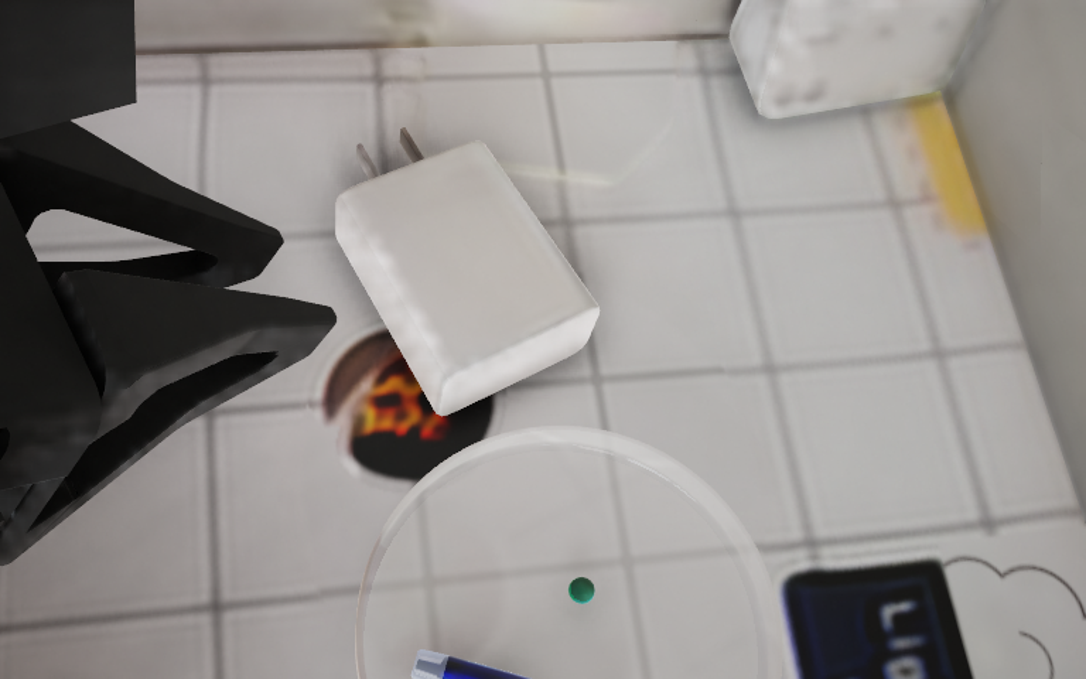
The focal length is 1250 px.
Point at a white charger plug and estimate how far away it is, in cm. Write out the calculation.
Location: (454, 290)
Edges: (407, 165), (527, 377)
Span in the image = √((527 − 407)² + (377 − 165)²) = 244 px
Real span ≈ 6.1 cm
Depth = focal length × real span / span in the image = 1250 × 6.1 / 244 = 31.2 cm
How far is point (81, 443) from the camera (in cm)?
19.0
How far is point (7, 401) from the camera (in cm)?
17.8
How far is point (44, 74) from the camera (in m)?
0.142
